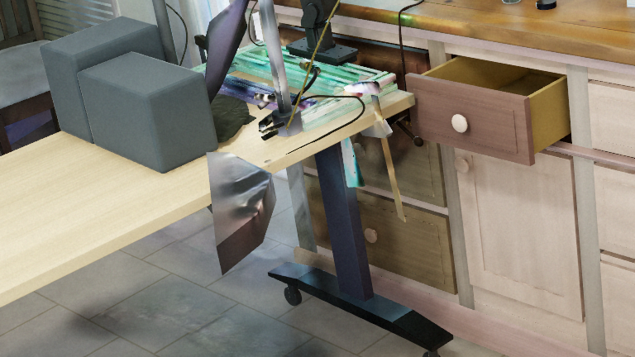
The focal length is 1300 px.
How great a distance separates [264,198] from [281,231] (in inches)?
65.91

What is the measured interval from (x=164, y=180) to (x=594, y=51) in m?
0.91

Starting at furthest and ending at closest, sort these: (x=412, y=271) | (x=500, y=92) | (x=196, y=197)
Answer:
(x=412, y=271) > (x=500, y=92) > (x=196, y=197)

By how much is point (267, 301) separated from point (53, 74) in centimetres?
105.4

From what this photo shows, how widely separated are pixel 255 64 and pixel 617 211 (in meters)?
0.93

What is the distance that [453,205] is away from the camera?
3179mm

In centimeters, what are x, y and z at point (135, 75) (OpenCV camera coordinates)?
(-38.6, -21.8, 274.5)

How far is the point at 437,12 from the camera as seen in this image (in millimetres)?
2950

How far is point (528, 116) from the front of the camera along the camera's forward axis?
269.4 cm

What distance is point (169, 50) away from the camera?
3069 mm

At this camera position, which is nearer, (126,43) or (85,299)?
(126,43)

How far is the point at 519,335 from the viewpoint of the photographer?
317.2 cm

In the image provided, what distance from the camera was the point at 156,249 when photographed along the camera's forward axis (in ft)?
13.39

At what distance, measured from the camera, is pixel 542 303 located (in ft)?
10.07

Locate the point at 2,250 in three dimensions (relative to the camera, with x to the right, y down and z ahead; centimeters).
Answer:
(-60.4, 13.9, 248.7)

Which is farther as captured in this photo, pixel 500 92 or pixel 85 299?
pixel 85 299

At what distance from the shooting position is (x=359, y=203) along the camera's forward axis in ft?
11.27
